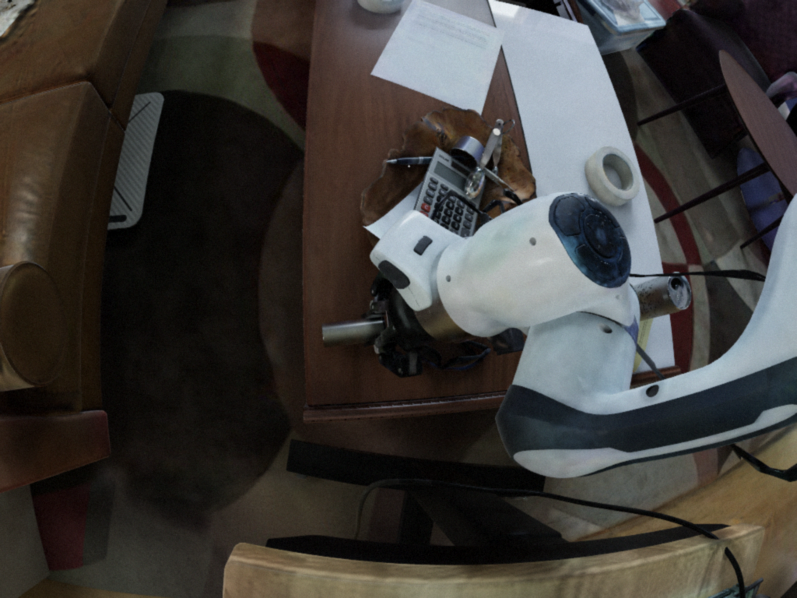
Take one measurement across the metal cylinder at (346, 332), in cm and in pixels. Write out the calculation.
True size ≈ 7.7 cm
Endpoints: (323, 335), (383, 328)
Size in the image = √((383 - 323)² + (335 - 328)²) = 60 px
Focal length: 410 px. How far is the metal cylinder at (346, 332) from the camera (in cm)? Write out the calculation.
Depth = focal length · true size / size in the image = 410 · 7.7 / 60 = 52.6 cm
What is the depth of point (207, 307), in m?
0.928
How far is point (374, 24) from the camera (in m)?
0.696
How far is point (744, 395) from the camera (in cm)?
15.1
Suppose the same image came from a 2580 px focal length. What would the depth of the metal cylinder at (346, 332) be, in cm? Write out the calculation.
Depth = focal length · true size / size in the image = 2580 · 7.7 / 60 = 331.1 cm
